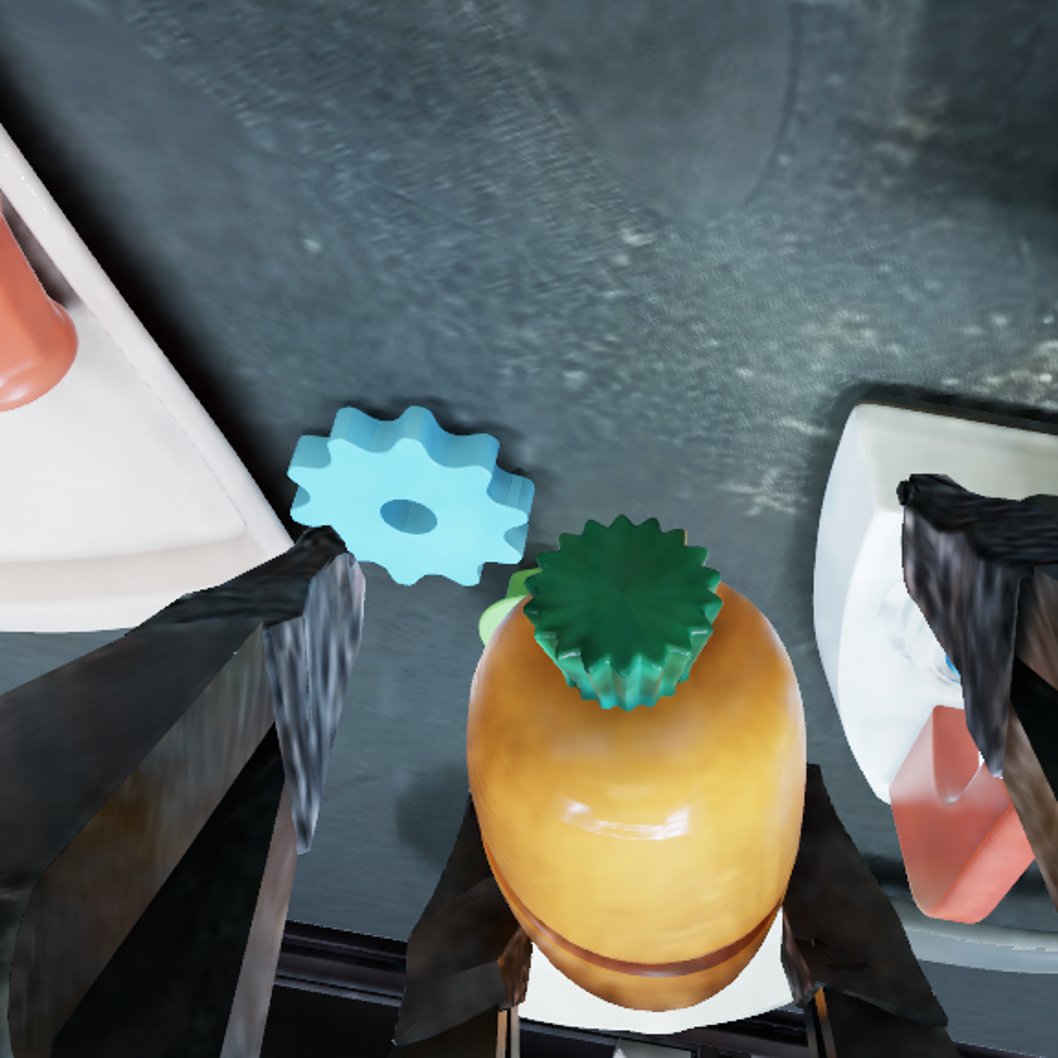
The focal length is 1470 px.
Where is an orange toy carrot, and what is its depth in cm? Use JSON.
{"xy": [627, 682], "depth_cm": 12.6}
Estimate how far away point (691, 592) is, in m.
0.129
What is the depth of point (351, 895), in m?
0.529
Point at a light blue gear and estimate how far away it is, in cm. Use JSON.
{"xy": [379, 485], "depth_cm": 31.1}
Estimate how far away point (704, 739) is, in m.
0.133
